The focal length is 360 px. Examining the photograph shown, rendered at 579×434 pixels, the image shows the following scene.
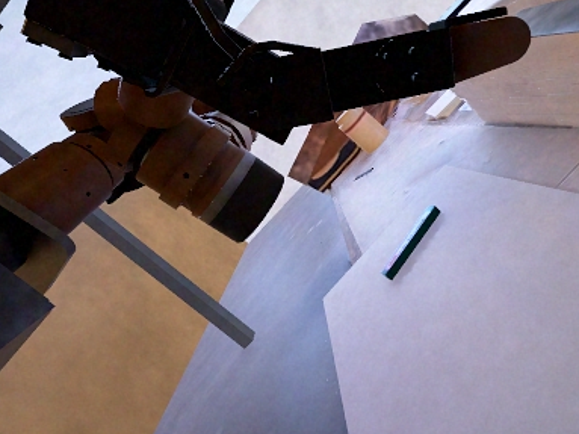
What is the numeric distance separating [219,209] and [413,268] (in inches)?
10.19

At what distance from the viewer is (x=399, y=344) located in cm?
37.4

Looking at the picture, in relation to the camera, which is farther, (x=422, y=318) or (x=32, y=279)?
(x=32, y=279)

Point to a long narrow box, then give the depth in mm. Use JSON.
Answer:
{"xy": [402, 254], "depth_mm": 465}

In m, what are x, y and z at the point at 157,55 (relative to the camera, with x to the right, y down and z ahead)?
(-0.044, -0.055, 0.117)

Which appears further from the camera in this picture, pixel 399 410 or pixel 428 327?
pixel 428 327

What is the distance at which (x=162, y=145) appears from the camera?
29.1 cm

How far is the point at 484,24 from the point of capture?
10.5 centimetres

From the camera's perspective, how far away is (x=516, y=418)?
23.2 centimetres

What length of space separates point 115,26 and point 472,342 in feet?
1.052

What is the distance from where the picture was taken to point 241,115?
113 mm

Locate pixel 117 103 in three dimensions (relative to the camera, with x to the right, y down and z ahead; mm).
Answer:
(-284, -194, 600)

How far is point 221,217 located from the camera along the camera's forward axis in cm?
31.6

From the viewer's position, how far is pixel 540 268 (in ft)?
0.924

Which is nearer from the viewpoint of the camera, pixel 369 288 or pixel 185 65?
pixel 185 65

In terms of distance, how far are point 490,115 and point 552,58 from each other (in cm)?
22.5

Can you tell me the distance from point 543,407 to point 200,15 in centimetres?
27.8

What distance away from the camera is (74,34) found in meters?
0.111
